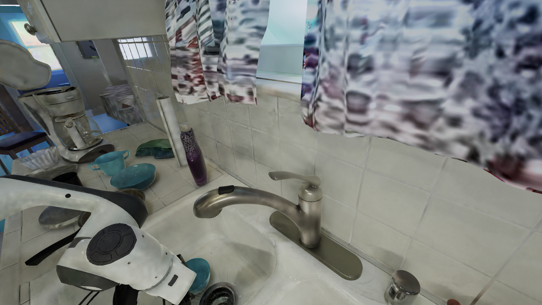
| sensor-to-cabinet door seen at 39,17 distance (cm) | 49 |
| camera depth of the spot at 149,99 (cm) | 118 |
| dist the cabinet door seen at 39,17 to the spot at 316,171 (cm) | 74 |
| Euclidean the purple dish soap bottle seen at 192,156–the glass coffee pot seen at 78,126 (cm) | 63 |
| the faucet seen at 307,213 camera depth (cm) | 46 |
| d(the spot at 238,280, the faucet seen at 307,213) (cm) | 38 |
